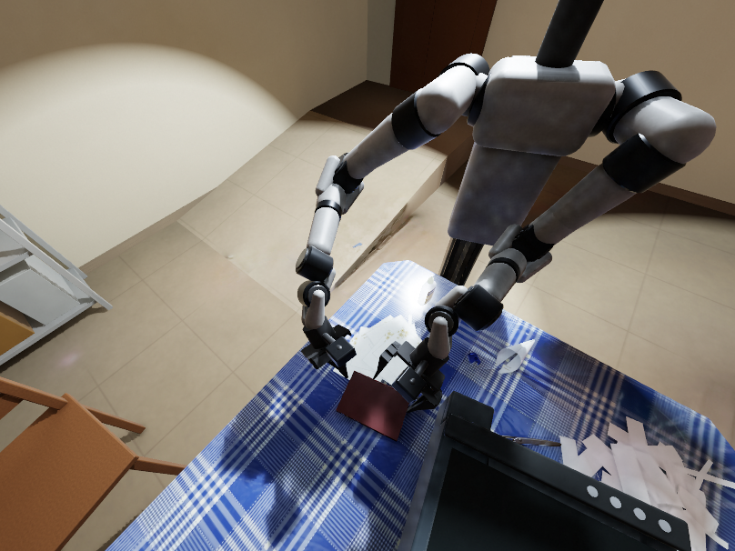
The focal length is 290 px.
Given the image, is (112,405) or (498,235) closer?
(498,235)

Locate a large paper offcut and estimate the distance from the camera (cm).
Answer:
(630,487), 59.3 cm

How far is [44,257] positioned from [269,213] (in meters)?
1.253

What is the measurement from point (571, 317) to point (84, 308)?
280.1 centimetres

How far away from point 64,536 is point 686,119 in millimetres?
1608

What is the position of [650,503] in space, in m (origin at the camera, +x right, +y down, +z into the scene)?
(0.524, 0.432, 0.577)

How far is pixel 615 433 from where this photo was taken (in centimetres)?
66.1

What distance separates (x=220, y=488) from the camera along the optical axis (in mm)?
555

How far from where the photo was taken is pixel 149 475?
1127mm

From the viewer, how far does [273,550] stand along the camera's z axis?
1.651ft

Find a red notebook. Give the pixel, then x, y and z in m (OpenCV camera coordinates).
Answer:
(384, 401), at (0.031, 0.300, 0.671)

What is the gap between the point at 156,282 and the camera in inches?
69.91

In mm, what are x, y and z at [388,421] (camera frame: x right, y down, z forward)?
(40, 334, 645)

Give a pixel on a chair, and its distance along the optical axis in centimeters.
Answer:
(77,453), 79.6 centimeters

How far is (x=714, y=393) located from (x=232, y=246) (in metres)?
2.735

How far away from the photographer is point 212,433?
4.084 ft

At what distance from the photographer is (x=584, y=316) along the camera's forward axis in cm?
172.2

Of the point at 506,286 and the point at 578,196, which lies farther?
the point at 578,196

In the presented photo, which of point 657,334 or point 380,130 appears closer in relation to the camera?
point 380,130

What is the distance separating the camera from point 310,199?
2.153 metres
